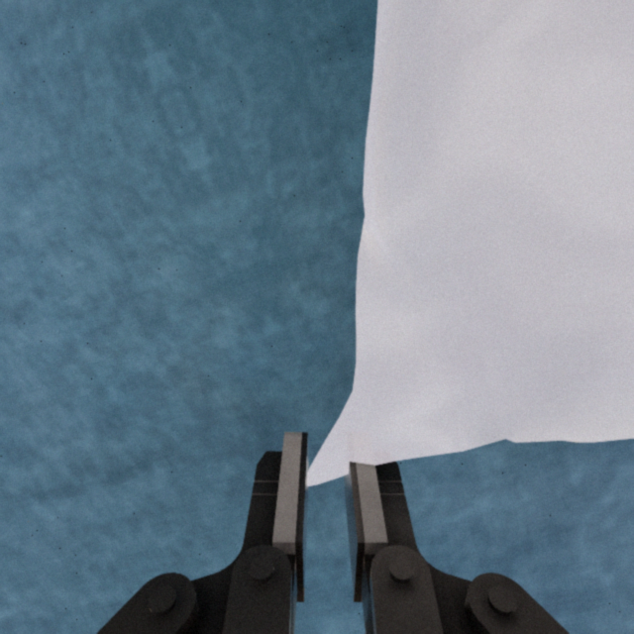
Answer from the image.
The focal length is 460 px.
(1) Find the distance between the spot at (275,274) and the camera. Measure in cm. Tell me briefly.
Solution: Roughly 17.4 centimeters from the viewpoint.
(2) Find the distance between the spot at (242,77) and the camera. Measure in cm. Tell me briefly.
Solution: Roughly 15.2 centimeters from the viewpoint.
(3) Find the distance between the spot at (7,46) and the camera. Measure in cm. Tell me briefly.
Solution: Roughly 15.2 centimeters from the viewpoint.
(4) Find the distance between the spot at (321,166) and the camera. Measure in cm. Tell me briefly.
Solution: Roughly 16.0 centimeters from the viewpoint.
